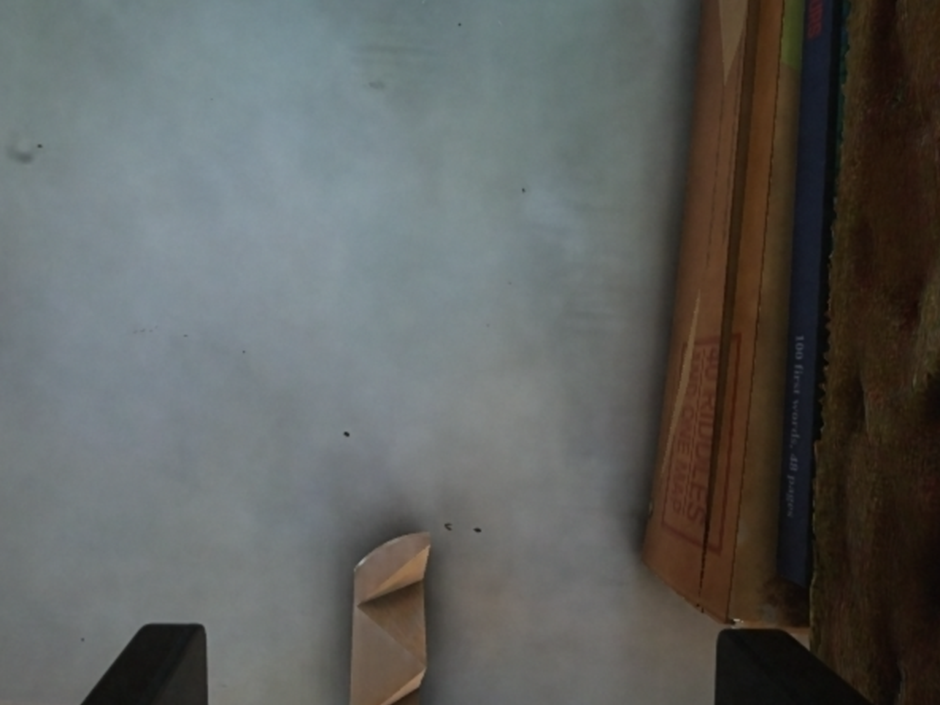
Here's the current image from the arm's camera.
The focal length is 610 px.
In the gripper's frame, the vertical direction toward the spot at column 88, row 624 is down.
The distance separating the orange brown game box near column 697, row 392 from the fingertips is 13.0 cm.
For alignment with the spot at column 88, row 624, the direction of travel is left.
